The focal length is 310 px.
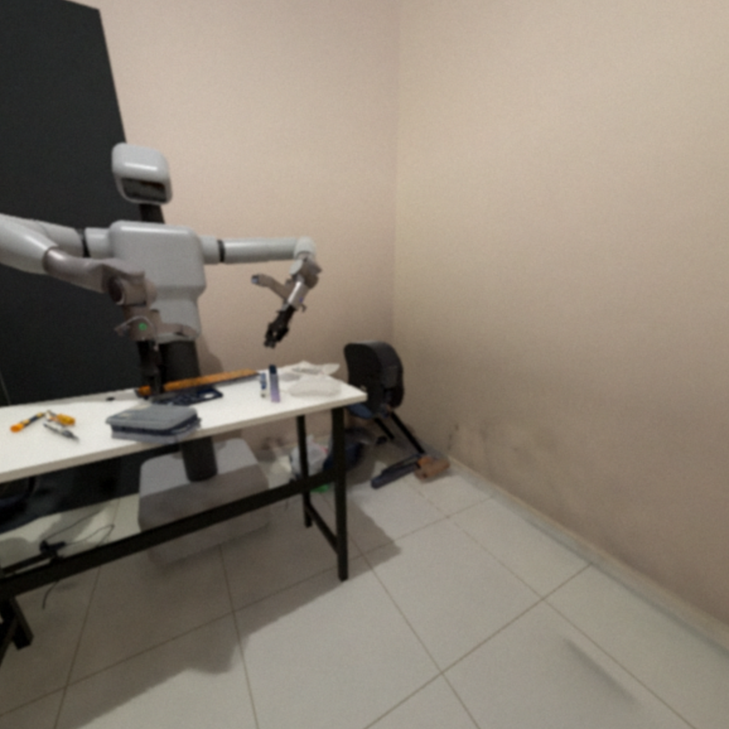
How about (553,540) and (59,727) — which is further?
(553,540)

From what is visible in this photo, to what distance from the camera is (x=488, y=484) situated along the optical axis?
158.7 cm

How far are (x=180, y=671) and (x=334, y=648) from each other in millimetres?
439

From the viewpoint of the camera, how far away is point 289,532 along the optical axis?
129.7 cm

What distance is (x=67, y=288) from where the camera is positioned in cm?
130.8

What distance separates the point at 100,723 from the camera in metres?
0.66

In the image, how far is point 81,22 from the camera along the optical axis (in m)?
1.24

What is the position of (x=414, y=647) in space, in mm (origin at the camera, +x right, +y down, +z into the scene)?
(145, 867, 855)

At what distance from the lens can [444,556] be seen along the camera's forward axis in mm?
1186

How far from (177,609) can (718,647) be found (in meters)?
1.69

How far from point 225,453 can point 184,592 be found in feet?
1.95

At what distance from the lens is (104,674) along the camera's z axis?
761 mm

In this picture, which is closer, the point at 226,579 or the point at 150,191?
the point at 150,191

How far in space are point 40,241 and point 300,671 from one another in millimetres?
1273

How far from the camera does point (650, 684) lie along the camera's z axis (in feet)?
2.58

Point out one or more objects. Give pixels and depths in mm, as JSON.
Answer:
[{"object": "translucent grey case", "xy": [159, 419], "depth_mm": 610}]

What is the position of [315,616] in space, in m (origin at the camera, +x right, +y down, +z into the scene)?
(-0.166, 0.851, 0.939)

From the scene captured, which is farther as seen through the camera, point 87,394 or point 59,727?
point 87,394
